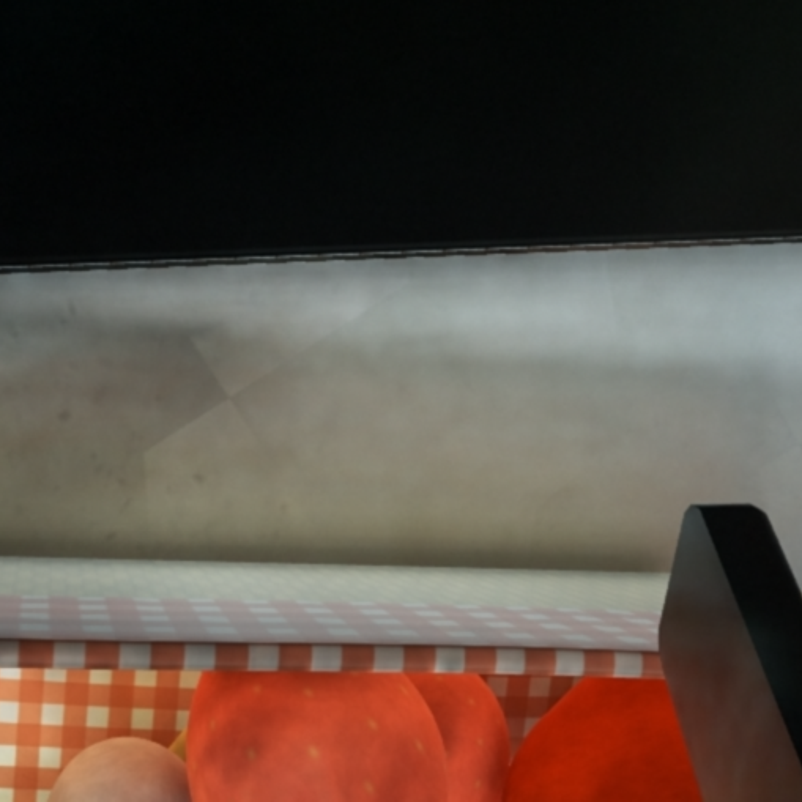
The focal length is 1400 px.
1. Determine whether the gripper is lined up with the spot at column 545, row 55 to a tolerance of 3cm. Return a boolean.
false
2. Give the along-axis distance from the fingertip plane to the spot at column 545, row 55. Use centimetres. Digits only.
16.4
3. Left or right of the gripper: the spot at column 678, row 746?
right
